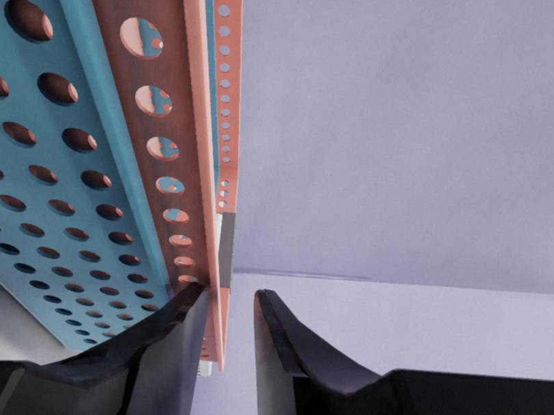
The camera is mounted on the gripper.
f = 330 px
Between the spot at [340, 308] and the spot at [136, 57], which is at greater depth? spot at [340, 308]
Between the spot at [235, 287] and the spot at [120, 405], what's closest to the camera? spot at [120, 405]
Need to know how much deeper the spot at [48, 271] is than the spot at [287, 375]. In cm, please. 6.4
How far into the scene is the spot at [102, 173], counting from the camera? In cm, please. 9.2
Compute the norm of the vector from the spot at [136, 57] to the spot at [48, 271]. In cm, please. 11.3
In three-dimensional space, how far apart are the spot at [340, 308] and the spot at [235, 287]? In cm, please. 24.8
